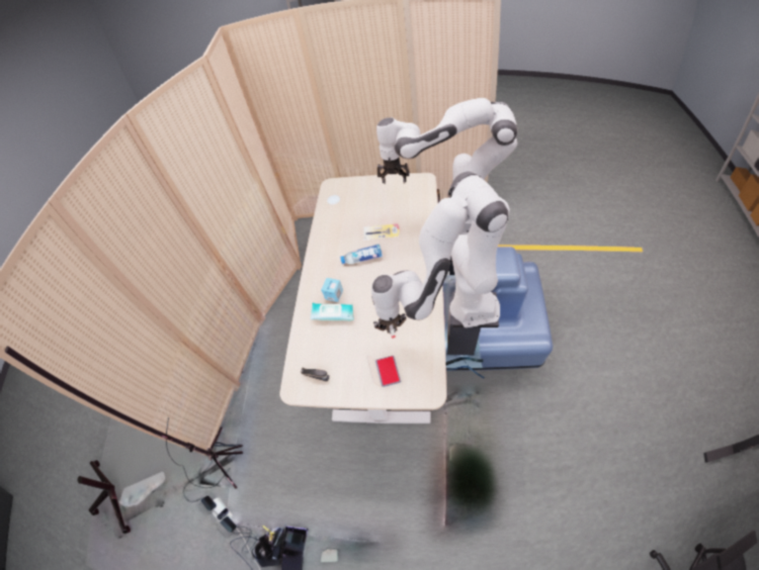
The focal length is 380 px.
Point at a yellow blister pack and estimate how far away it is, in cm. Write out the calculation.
Position in the image: (369, 231)
Opposite edges: (363, 233), (399, 229)
Size in the image = √((399 − 363)² + (233 − 229)²) = 36 px
Physical size ≈ 18.6 cm
Distance from the camera = focal length × physical size ÷ size in the image = 380 × 18.6 ÷ 36 = 196.3 cm
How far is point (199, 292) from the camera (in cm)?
187.8
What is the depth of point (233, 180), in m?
1.92
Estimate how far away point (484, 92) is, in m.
2.03
